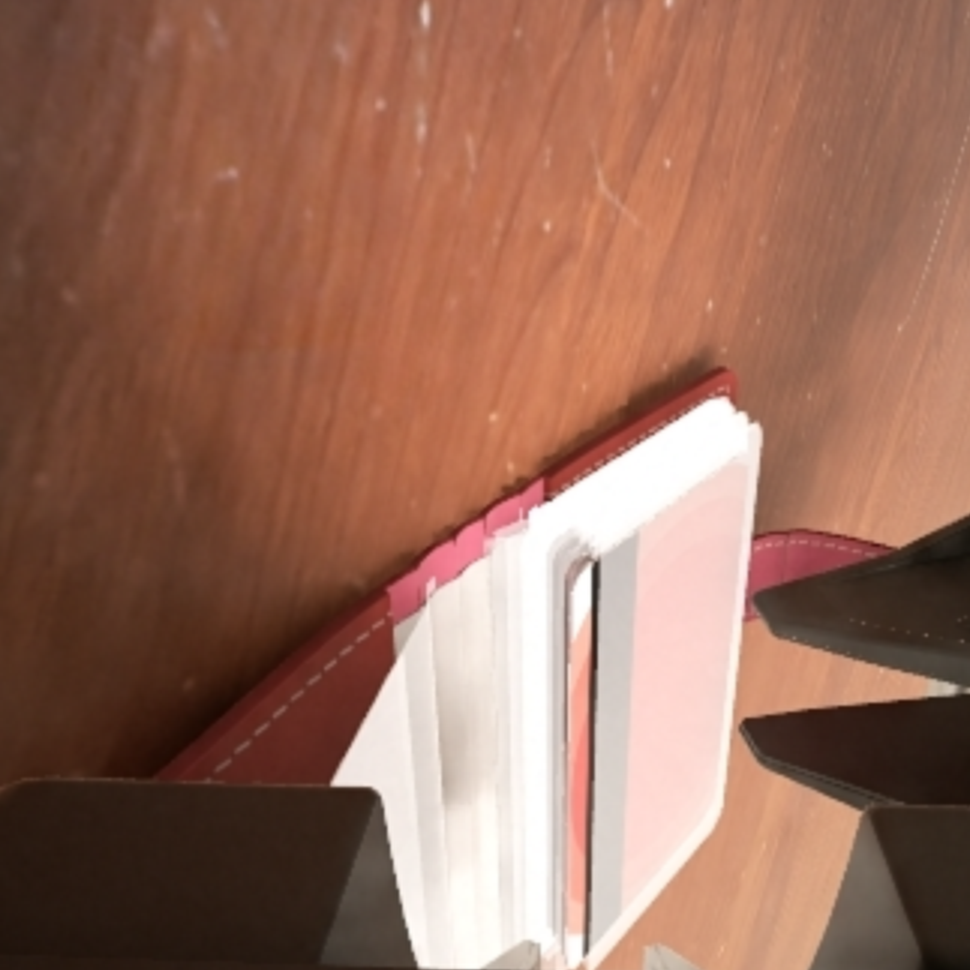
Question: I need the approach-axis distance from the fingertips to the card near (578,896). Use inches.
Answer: 1.2 in

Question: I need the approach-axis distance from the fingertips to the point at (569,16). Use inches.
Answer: 1.9 in

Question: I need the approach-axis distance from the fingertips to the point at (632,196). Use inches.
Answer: 2.6 in

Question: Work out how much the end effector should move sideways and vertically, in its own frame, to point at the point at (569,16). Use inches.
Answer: 0.2 in to the left, 4.7 in up

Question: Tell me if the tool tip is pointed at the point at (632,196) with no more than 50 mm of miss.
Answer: no

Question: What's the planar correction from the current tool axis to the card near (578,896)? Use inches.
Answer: 0.1 in to the left, 0.7 in down

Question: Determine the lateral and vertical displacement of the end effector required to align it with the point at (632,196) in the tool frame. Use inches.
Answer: 0.2 in to the right, 3.7 in up

